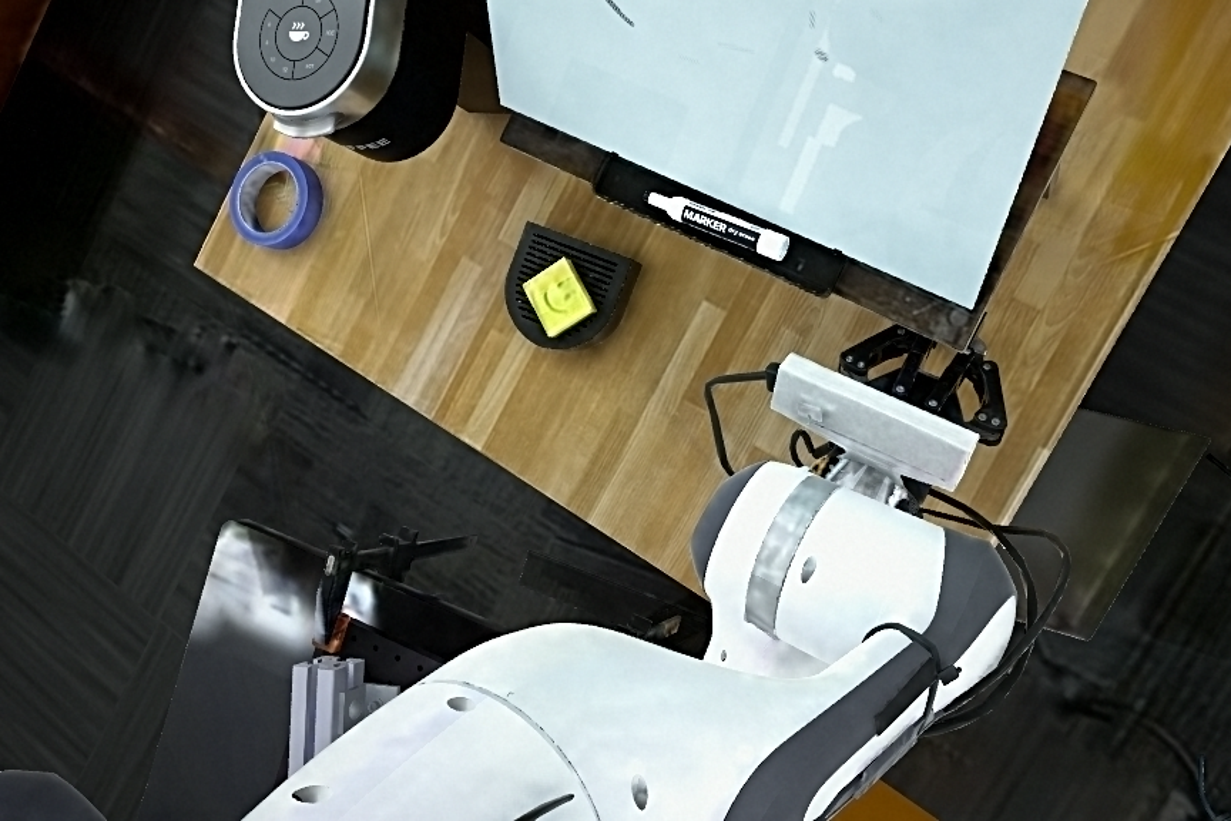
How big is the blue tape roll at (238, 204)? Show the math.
Actual size ≈ 10.3 cm
Opposite edges: (261, 246), (291, 155)
Size in pixels = √((291 - 261)² + (246 - 155)²) = 96 px
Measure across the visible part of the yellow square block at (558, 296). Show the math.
Actual size ≈ 6.1 cm
Opposite edges: (544, 270), (574, 324)
Size in pixels = √((574 - 544)² + (324 - 270)²) = 62 px
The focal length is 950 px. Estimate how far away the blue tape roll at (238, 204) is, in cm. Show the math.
Distance from the camera = focal length · actual size / size in pixels = 950 · 10.3 / 96 = 101.9 cm
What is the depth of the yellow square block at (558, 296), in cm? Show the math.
Distance from the camera = focal length · actual size / size in pixels = 950 · 6.1 / 62 = 93.5 cm
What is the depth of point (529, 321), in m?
0.922
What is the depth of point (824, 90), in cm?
57.9
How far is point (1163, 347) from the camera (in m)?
1.468
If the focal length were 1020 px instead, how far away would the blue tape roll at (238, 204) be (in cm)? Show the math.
Distance from the camera = focal length · actual size / size in pixels = 1020 · 10.3 / 96 = 109.4 cm
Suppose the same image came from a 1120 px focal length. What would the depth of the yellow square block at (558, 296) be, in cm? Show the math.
Distance from the camera = focal length · actual size / size in pixels = 1120 · 6.1 / 62 = 110.2 cm
